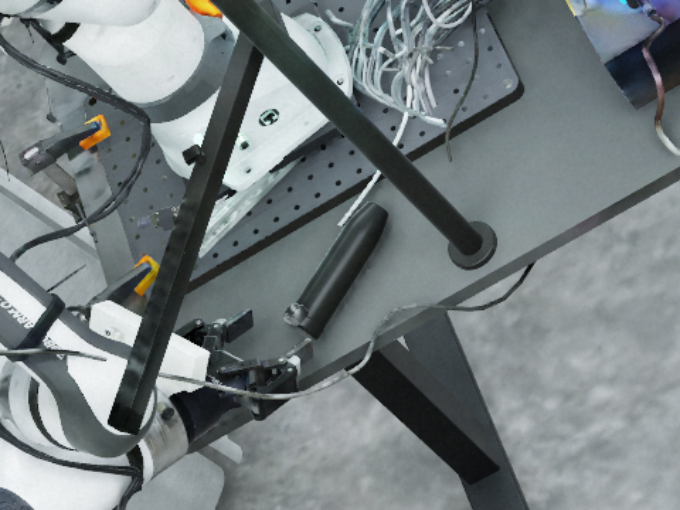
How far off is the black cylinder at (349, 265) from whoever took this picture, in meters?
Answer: The black cylinder at (349, 265) has a depth from the camera of 2.27m.
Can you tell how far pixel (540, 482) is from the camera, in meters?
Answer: The image puts pixel (540, 482) at a depth of 3.15m.
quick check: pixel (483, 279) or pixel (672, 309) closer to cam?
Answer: From the camera's viewpoint, the closer of pixel (483, 279) and pixel (672, 309) is pixel (483, 279).
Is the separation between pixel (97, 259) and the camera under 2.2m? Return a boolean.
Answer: false
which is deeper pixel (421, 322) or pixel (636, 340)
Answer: Comparing pixel (636, 340) and pixel (421, 322), the more distant object is pixel (636, 340).
